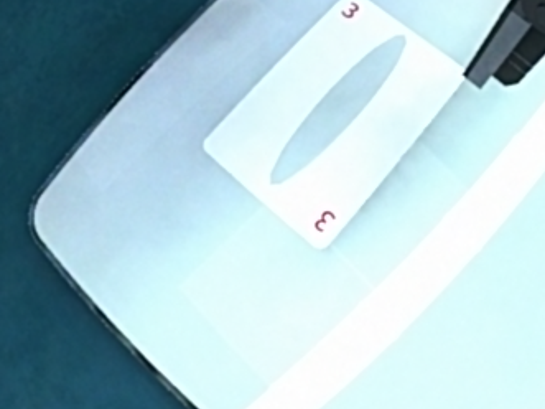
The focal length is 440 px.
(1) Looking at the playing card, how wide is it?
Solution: about 57 mm
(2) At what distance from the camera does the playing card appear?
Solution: about 150 mm
